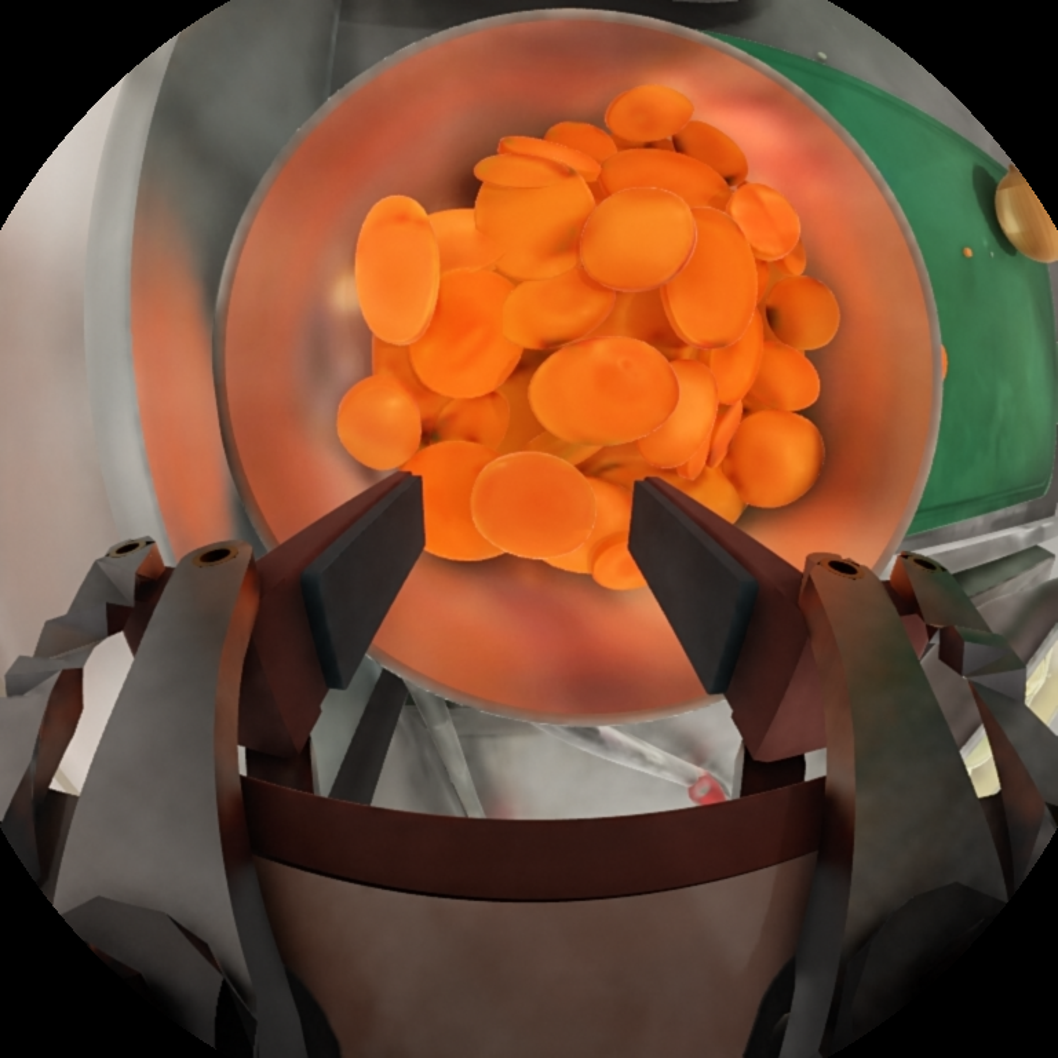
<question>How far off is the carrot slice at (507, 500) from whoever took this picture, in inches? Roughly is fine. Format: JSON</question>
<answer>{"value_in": 5}</answer>
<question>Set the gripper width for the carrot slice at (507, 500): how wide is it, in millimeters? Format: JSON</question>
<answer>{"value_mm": 38}</answer>
